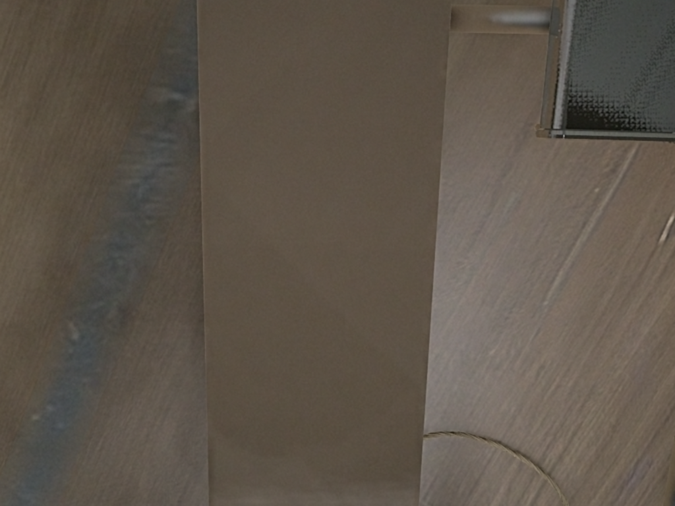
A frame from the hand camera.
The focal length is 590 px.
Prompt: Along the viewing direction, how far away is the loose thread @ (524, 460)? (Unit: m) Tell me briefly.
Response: Roughly 0.251 m from the viewpoint.

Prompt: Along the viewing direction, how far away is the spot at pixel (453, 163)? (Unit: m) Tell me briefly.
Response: Roughly 0.223 m from the viewpoint.

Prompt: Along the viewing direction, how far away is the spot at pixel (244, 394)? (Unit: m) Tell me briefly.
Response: Roughly 0.073 m from the viewpoint.

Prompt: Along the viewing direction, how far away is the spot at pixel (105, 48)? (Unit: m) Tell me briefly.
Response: Roughly 0.209 m from the viewpoint.

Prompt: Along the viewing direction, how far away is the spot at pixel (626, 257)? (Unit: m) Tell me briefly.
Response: Roughly 0.234 m from the viewpoint.

